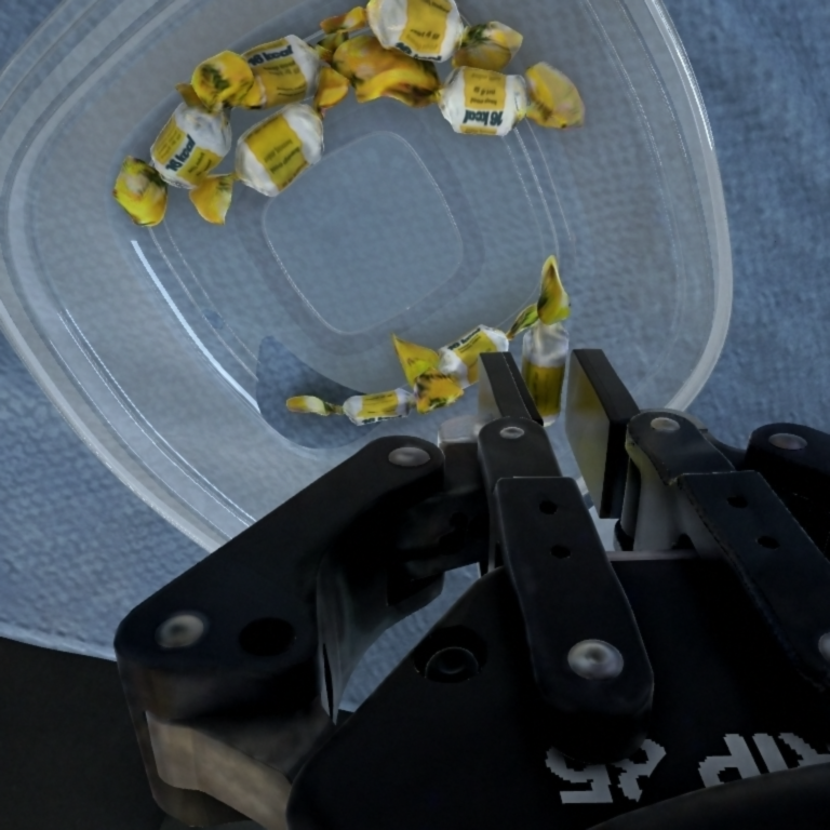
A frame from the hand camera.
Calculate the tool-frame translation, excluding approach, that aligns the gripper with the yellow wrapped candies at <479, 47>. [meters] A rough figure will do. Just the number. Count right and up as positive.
-0.01, 0.07
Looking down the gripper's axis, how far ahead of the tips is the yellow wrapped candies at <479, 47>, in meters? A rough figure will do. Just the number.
0.08
